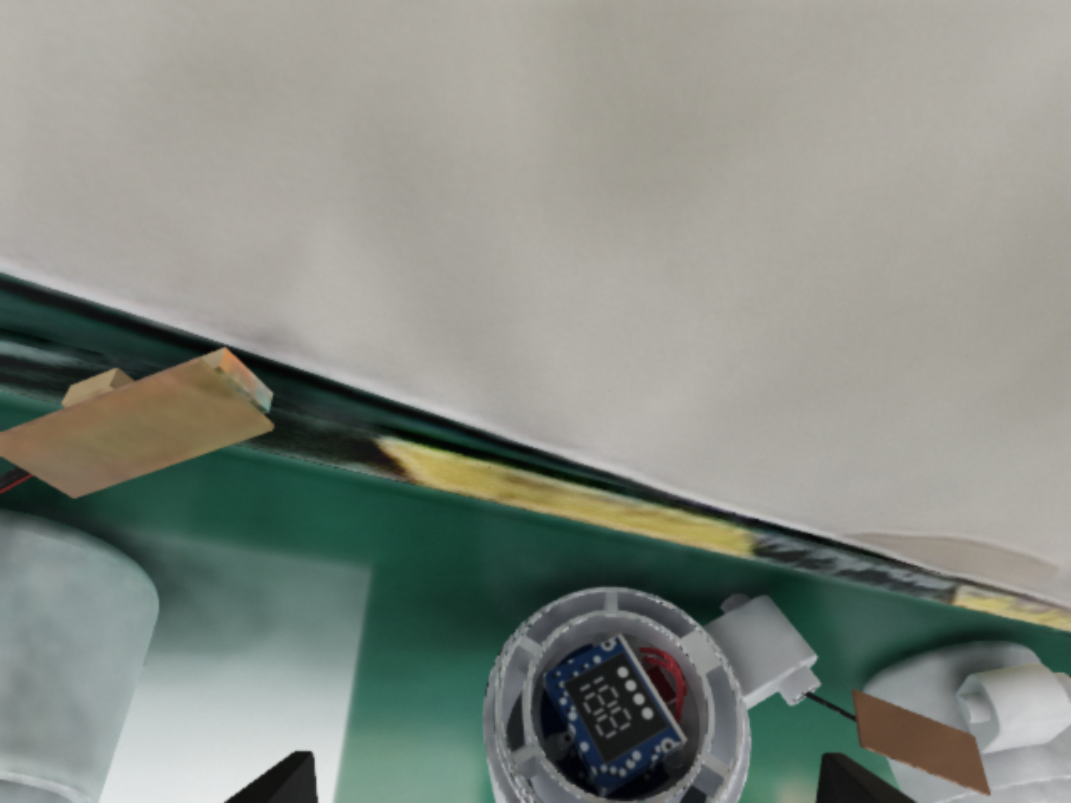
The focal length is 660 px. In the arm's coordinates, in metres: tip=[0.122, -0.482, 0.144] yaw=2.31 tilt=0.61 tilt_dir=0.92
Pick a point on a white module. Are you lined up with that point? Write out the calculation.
White module: at (606, 695)
Going straight down, the gripper lands at: (533, 516)
Offset right in the picture ≈ 0.013 m
Offset up in the picture ≈ -0.029 m
Picture right, in the arm's axes = (cos(yaw), sin(yaw)) = (cos(2.31), sin(2.31)) = (-0.674, 0.739)
Picture up, in the arm's axes = (-sin(yaw), cos(yaw)) = (-0.739, -0.674)
Move = offset right * picture right + offset up * picture up = 0.013 * (-0.674, 0.739) + (-0.029) * (-0.739, -0.674) = (0.013, 0.029) m
Target = tip + move = (0.122, -0.482) + (0.013, 0.029) = (0.135, -0.453) m
Distance to move = sqrt(0.013^2 + 0.029^2) = 0.032 m
Lined up (within 0.02 m)? 0.032 >= 0.02, so no
